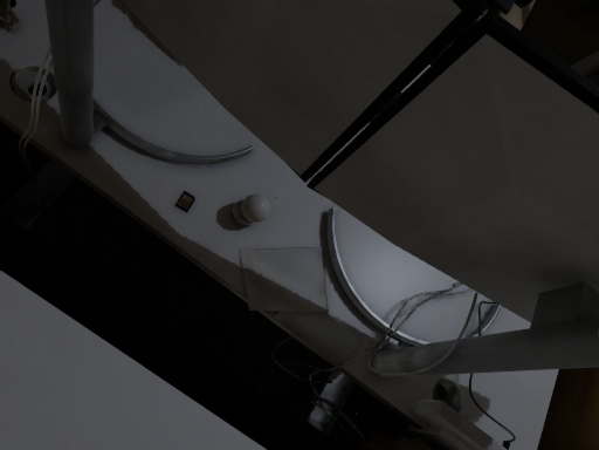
Query: distance camera the flat white square sheet at (291, 292)
Answer in metres. Roughly is fine.
Result: 0.82 m
Query: Depth of point (387, 301) from the viewer? Answer in metres. Roughly is fine.
Result: 0.89 m
Query: What's the depth to point (102, 263)? Answer in metres. Roughly is fine.
Result: 1.47 m
Query: Between point (228, 254) and point (500, 27), which is further from where the shot was taken?
Result: Point (228, 254)
Query: From the camera, how far is point (74, 232)? Answer in metres. Roughly is fine.
Result: 1.47 m
Query: please estimate depth for point (247, 22)
Answer in metres. Roughly is fine.
Result: 0.48 m
